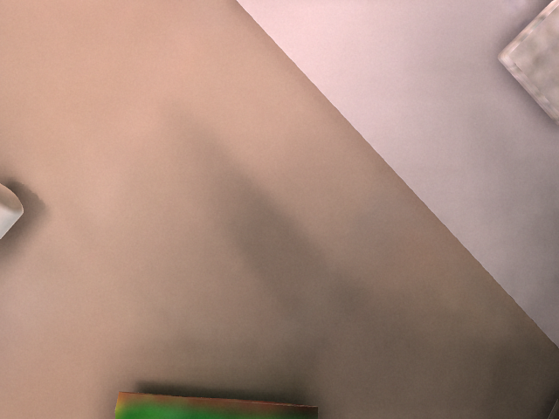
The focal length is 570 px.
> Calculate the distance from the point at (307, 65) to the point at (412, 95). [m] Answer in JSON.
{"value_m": 0.027}
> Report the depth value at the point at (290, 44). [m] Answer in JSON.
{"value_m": 0.137}
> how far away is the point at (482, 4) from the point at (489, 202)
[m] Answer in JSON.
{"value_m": 0.048}
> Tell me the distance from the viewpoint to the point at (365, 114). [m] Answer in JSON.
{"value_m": 0.141}
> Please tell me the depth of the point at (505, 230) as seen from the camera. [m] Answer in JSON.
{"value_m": 0.148}
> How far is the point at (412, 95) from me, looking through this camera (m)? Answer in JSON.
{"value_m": 0.140}
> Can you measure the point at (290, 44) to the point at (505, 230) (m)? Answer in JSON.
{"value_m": 0.073}
